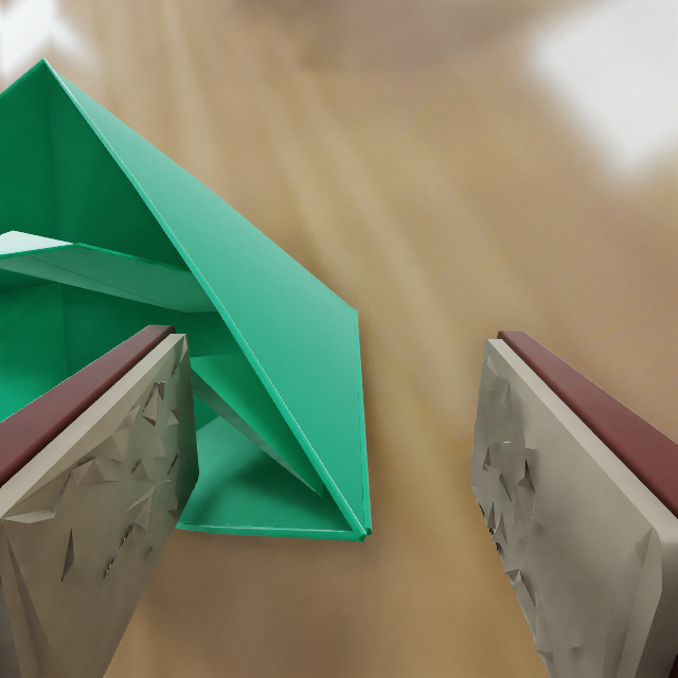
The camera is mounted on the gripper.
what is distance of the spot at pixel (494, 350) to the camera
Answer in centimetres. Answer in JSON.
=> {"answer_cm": 6.2}
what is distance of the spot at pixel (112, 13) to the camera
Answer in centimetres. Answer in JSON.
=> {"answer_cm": 21.1}
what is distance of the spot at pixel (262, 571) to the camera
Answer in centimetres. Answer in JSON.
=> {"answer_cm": 10.8}
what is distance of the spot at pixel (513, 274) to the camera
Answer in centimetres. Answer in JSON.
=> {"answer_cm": 10.3}
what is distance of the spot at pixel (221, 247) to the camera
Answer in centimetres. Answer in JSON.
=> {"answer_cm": 7.5}
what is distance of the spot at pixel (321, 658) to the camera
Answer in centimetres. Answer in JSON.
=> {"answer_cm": 9.7}
